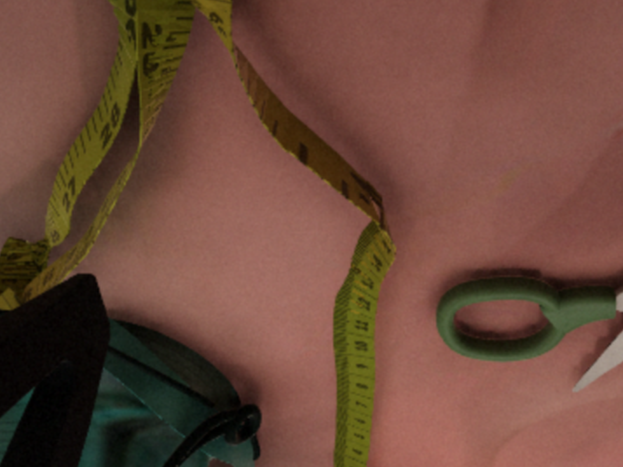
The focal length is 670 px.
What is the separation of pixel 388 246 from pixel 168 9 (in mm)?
80

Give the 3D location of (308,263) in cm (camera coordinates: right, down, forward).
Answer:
(-0.1, 0.9, 19.8)

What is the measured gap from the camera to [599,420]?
23.1 cm

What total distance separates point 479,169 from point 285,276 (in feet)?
0.22

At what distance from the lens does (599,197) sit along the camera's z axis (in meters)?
0.17

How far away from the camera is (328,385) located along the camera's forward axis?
237 mm

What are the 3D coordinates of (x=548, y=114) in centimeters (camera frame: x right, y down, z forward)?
(5.6, -2.8, 15.3)

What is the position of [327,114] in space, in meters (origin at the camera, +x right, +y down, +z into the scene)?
(0.004, -0.029, 0.162)

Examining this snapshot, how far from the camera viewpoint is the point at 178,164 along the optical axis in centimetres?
17.9

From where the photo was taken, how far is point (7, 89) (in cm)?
17.0

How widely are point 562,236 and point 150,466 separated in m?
0.15

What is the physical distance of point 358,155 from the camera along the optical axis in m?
0.17

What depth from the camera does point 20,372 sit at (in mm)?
94

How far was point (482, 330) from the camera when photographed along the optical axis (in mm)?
207

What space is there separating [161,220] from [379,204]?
0.211ft

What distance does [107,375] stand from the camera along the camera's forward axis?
216mm

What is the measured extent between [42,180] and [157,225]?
0.03 meters
